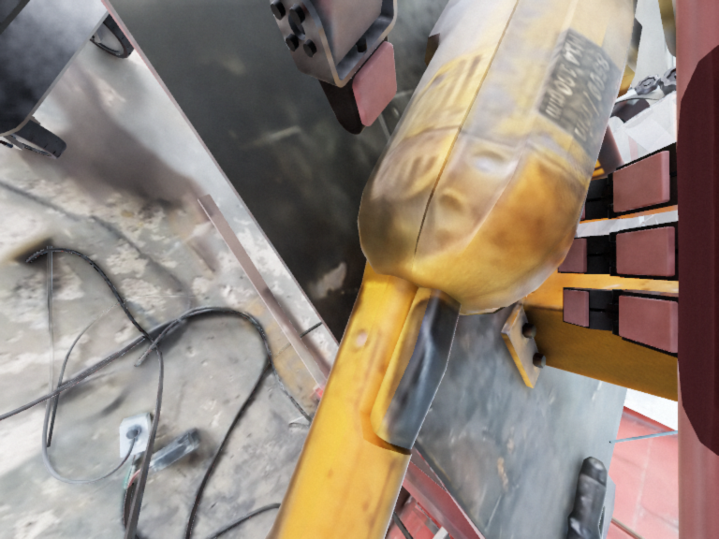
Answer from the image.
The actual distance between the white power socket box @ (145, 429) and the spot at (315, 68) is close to one hundred eight centimetres.
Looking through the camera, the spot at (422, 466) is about one hundred twelve centimetres away.
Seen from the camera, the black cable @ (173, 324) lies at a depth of eighty centimetres.
